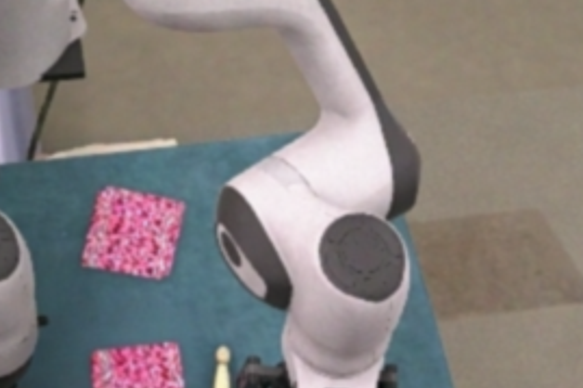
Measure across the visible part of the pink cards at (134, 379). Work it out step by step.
Real size ~ 9.0 cm
Edges: (93, 384), (181, 374)
Apparent size = sqrt((181 - 93)**2 + (384 - 374)**2) = 89 px
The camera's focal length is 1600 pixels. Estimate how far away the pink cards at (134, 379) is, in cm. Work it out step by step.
Depth = focal length * real size / apparent size = 1600 * 9.0 / 89 = 161.8 cm
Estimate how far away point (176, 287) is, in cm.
169.2
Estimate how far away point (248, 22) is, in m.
1.20
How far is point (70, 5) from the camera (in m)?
1.80
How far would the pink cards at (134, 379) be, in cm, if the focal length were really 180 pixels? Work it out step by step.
Depth = focal length * real size / apparent size = 180 * 9.0 / 89 = 18.2 cm
